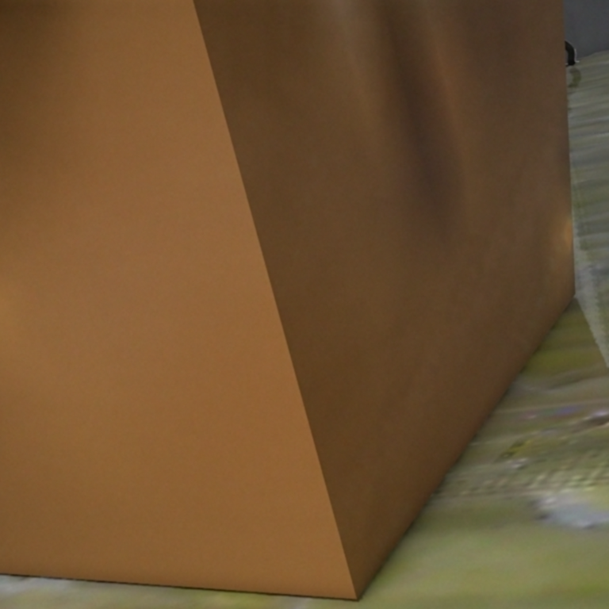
the spot at pixel 358,508 camera range (m)	0.33
sensor-to-spot at pixel 411,376 distance (m)	0.36
the spot at pixel 278,25 distance to camera (m)	0.33
nearer of the spot at pixel 499,118 and the spot at pixel 113,580	spot at pixel 113,580
range to the spot at pixel 137,277 (m)	0.34
